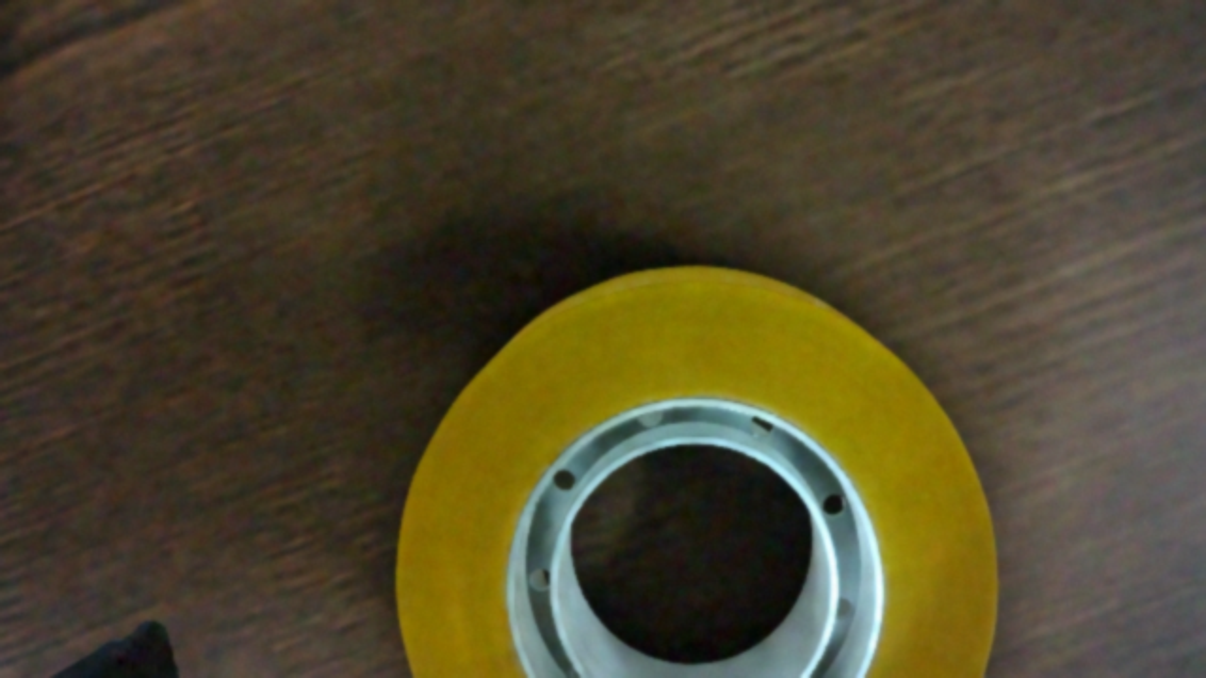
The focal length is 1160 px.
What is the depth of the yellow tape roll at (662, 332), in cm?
10.2
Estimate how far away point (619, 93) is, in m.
0.12
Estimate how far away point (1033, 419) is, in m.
0.12
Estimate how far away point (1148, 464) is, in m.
0.12
